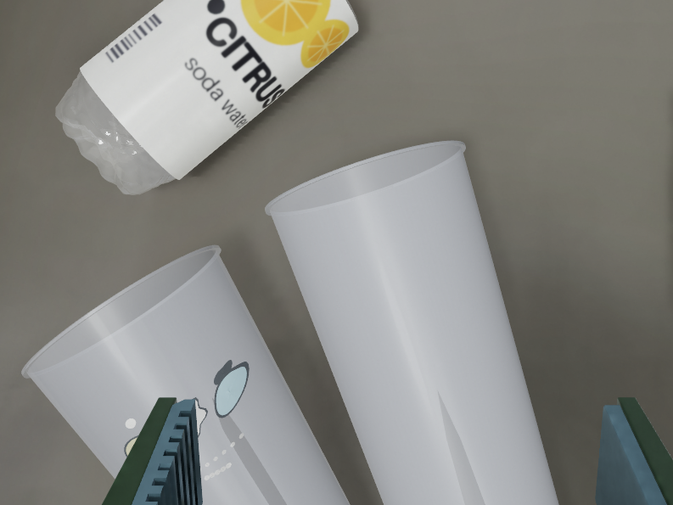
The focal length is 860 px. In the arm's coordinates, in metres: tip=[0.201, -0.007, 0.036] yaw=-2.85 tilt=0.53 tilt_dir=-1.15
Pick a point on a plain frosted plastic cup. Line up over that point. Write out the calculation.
Plain frosted plastic cup: at (419, 333)
Spot straight below the gripper: (416, 418)
Error right in the image ≈ 0.001 m
Error up in the image ≈ 0.028 m
Image right, in the arm's axes = (cos(yaw), sin(yaw)) = (cos(-2.85), sin(-2.85)) = (-0.958, -0.287)
Image up, in the arm's axes = (-sin(yaw), cos(yaw)) = (0.287, -0.958)
Move = error right × image right + error up × image up = 0.001 × (-0.958, -0.287) + 0.028 × (0.287, -0.958) = (0.007, -0.027) m
Goal = tip + move = (0.201, -0.007) + (0.007, -0.027) = (0.208, -0.034) m
Distance to move = √(0.007² + (-0.027)²) = 0.028 m
Lined up to begin with (within 0.02 m)? 0.028 ≥ 0.02, so no
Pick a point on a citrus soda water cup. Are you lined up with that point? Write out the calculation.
Citrus soda water cup: at (132, 131)
Spot straight below the gripper: (416, 418)
Error right in the image ≈ -0.108 m
Error up in the image ≈ 0.103 m
Image right, in the arm's axes = (cos(yaw), sin(yaw)) = (cos(-2.85), sin(-2.85)) = (-0.958, -0.287)
Image up, in the arm's axes = (-sin(yaw), cos(yaw)) = (0.287, -0.958)
Move = error right × image right + error up × image up = -0.108 × (-0.958, -0.287) + 0.103 × (0.287, -0.958) = (0.133, -0.068) m
Goal = tip + move = (0.201, -0.007) + (0.133, -0.068) = (0.334, -0.075) m
Distance to move = √(0.133² + (-0.068)²) = 0.149 m
Lined up (within 0.02 m)? 0.149 ≥ 0.02, so no
